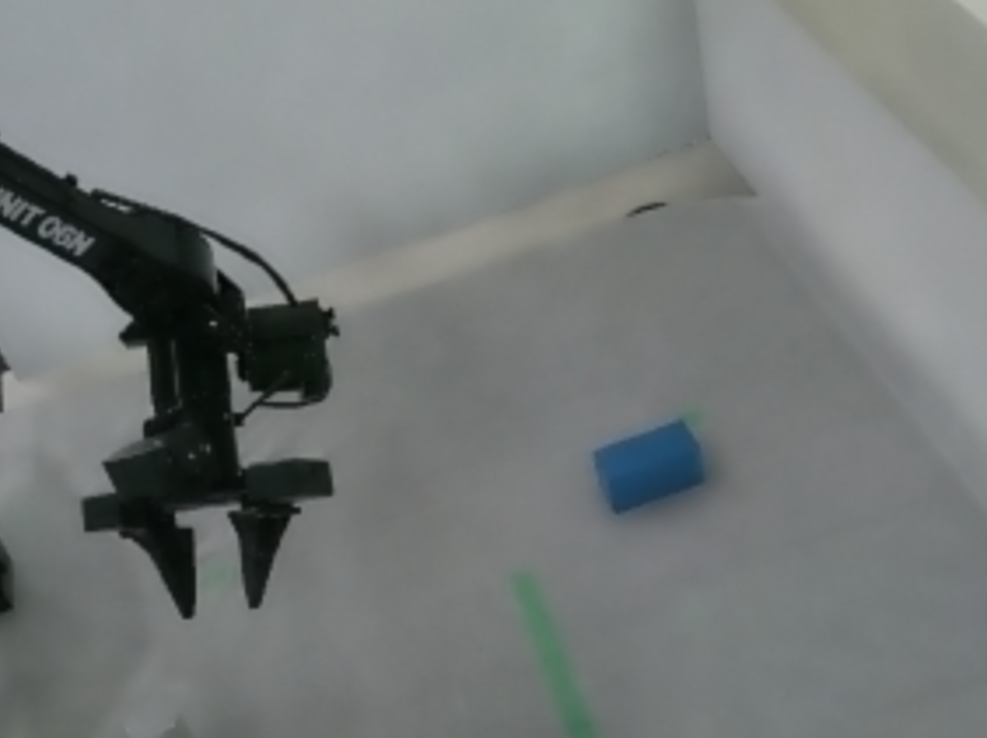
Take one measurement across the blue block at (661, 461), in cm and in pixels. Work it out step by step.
True span ≈ 8.7 cm
Edge pixels: (598, 485), (699, 448)
Span in pixels = √((699 − 598)² + (485 − 448)²) = 108 px
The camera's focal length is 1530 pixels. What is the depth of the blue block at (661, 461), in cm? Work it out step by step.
Distance = focal length × true span / span in pixels = 1530 × 8.7 / 108 = 123.2 cm
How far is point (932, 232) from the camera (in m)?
1.153
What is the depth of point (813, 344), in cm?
136.0
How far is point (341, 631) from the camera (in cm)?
123.9
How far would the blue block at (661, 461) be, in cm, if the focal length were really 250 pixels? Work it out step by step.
Distance = focal length × true span / span in pixels = 250 × 8.7 / 108 = 20.1 cm
